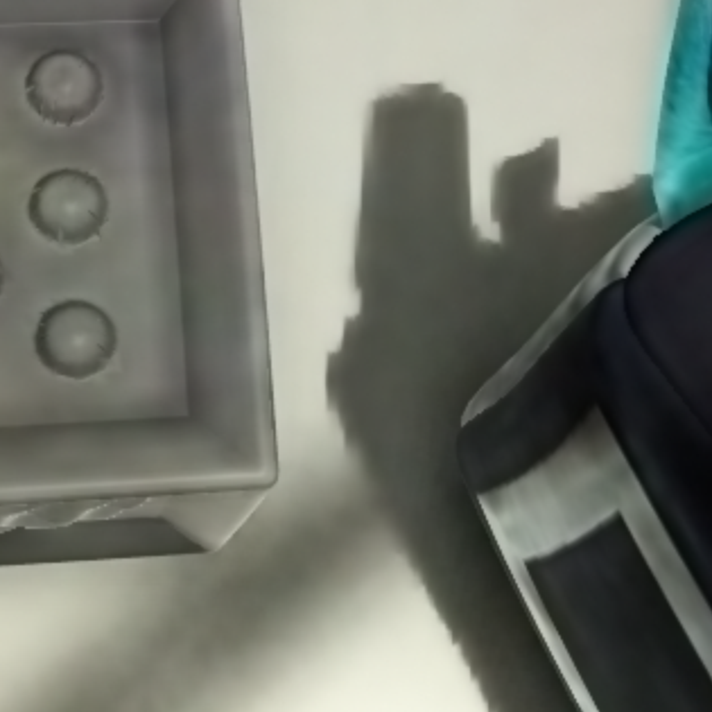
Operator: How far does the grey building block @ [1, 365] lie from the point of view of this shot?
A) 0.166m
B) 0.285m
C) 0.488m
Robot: A) 0.166m
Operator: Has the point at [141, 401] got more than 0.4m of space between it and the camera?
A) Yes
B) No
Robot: B) No
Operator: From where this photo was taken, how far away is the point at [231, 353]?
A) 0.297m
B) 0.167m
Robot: B) 0.167m
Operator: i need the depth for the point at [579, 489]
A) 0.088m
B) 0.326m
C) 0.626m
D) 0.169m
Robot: D) 0.169m
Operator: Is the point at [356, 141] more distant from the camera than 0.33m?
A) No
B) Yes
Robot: A) No
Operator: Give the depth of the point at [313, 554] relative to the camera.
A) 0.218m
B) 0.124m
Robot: A) 0.218m
